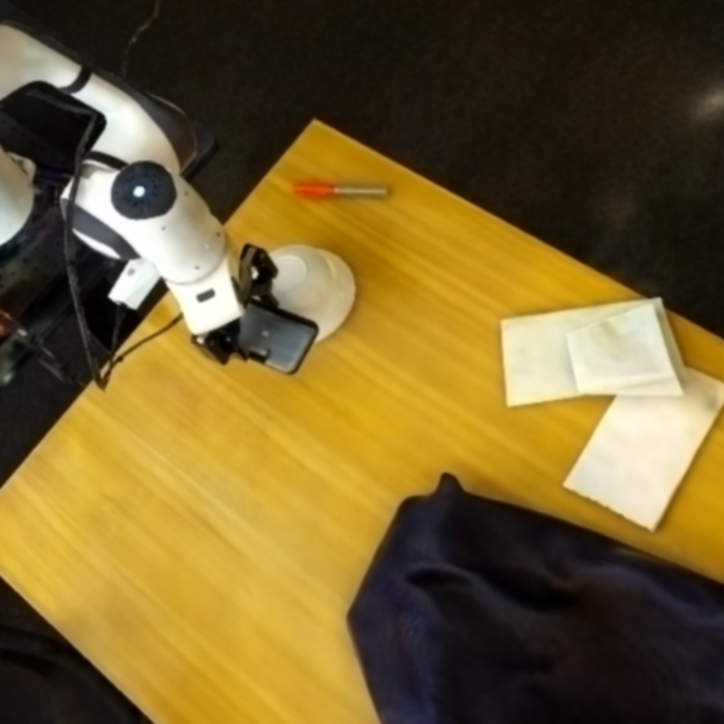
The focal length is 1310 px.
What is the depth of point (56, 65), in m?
1.38
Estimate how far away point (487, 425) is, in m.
1.57
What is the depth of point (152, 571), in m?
1.63
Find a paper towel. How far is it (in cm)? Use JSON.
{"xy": [600, 368], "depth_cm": 153.0}
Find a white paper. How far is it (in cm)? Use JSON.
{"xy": [643, 485], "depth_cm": 147.3}
